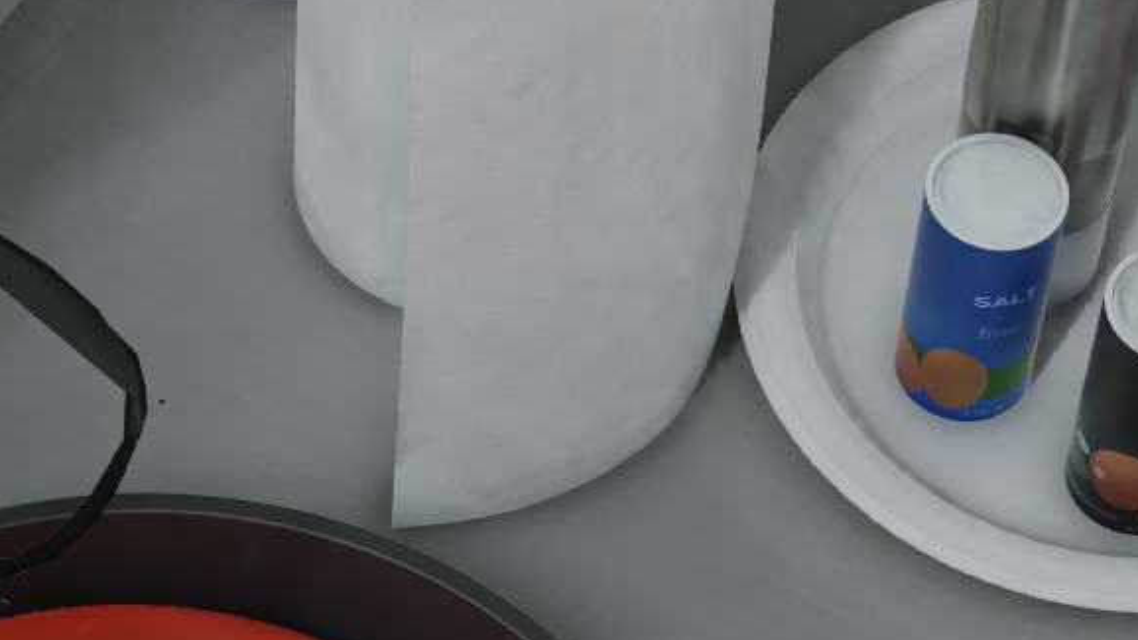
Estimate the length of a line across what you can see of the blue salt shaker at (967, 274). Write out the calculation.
True size ≈ 4.0 cm
Edge pixels: (911, 262), (1049, 292)
Size in pixels = √((1049 − 911)² + (292 − 262)²) = 141 px
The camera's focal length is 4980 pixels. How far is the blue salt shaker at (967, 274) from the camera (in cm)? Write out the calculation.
Distance = focal length × true size ÷ size in pixels = 4980 × 4.0 ÷ 141 = 141.3 cm
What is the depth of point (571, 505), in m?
1.448
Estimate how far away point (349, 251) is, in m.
1.477
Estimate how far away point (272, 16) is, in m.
1.548
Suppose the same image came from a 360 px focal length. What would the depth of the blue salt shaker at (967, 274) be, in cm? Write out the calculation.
Distance = focal length × true size ÷ size in pixels = 360 × 4.0 ÷ 141 = 10.2 cm
